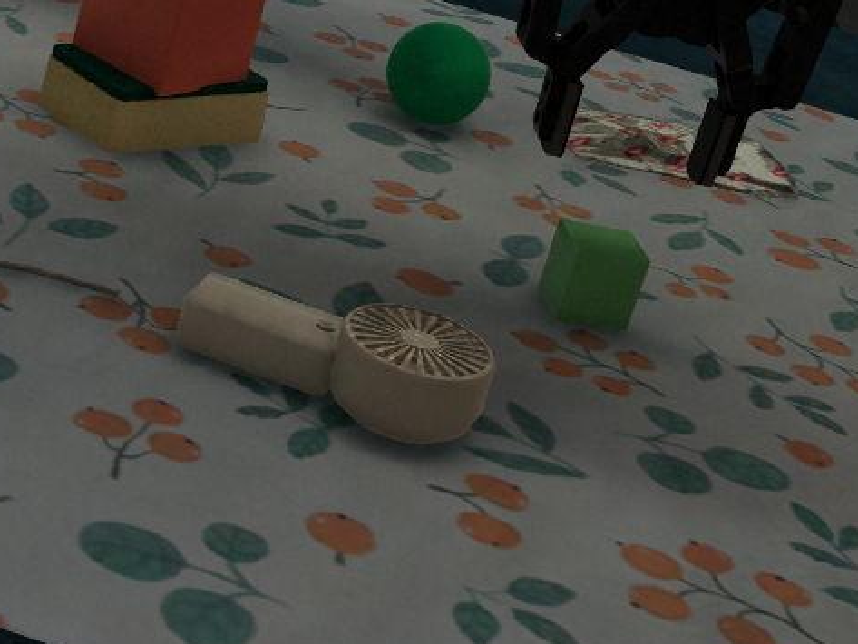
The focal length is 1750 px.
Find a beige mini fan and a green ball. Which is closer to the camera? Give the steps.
Beige mini fan: at (441, 390), depth ≈ 67.7 cm
Green ball: at (418, 78), depth ≈ 103.6 cm
Compare the depths: 67.7 < 103.6
Closer: beige mini fan
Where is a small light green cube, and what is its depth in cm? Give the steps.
Location: (601, 278)
Edges: (546, 261), (640, 290)
Span in pixels = √((640 − 546)² + (290 − 261)²) = 98 px
True span ≈ 4.9 cm
Distance = focal length × true span / span in pixels = 1750 × 4.9 / 98 = 87.5 cm
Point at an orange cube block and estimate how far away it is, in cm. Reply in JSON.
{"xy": [147, 2], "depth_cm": 90.6}
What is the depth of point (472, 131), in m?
1.072
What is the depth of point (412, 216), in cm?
92.0
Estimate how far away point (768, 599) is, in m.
0.646
